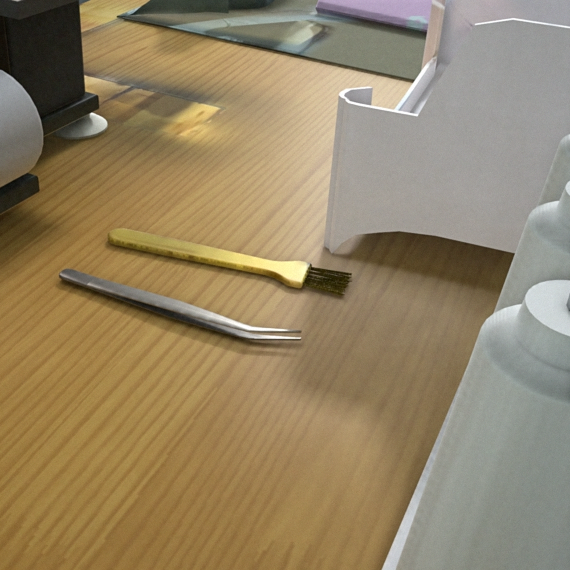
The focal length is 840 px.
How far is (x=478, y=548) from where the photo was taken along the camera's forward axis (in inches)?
7.24

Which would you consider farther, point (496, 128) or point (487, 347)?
point (496, 128)

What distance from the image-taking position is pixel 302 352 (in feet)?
1.151

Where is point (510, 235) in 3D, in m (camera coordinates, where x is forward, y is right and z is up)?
(0.381, 0.103, 0.023)

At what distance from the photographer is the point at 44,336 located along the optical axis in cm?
34.9

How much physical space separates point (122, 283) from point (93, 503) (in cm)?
13.3

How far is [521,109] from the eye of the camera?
352 millimetres

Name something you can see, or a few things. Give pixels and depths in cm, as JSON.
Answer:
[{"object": "yellow cleaning brush", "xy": [186, 251], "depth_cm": 40.6}, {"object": "grey sewing mat", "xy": [327, 32], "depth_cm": 73.9}, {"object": "silver metal tweezers", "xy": [231, 327], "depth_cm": 35.3}]

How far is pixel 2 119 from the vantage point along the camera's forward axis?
377mm

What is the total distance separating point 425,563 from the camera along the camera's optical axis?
200 mm

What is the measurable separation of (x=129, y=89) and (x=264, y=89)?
0.098 metres

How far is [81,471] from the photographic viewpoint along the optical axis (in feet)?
0.940

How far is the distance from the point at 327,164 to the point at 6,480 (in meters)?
0.294

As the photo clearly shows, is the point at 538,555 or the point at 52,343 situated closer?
the point at 538,555

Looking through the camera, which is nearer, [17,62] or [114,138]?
[17,62]

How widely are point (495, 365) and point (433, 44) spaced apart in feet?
1.448

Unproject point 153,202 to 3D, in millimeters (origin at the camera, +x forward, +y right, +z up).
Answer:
(455, -71, 45)

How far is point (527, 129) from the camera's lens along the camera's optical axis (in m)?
0.355
